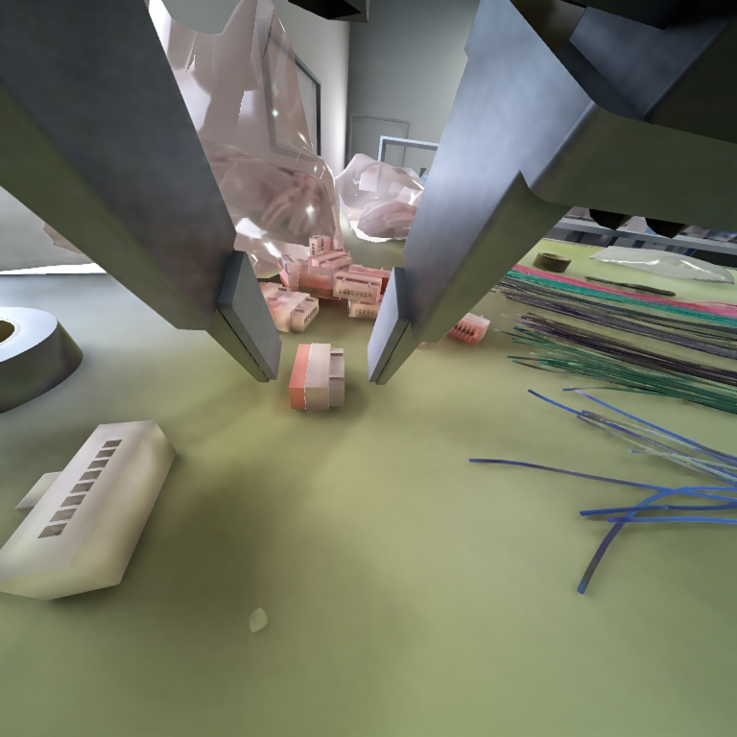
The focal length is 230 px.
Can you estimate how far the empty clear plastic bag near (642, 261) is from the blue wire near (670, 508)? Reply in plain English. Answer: The distance is about 64.4 cm.
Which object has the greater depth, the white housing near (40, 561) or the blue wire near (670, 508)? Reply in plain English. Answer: The blue wire is further away.
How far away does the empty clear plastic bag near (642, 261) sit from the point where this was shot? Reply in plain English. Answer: Roughly 46.6 cm.
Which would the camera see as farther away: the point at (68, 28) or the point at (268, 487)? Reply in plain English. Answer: The point at (268, 487) is farther.
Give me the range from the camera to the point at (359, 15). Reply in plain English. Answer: 4.4 cm or so.
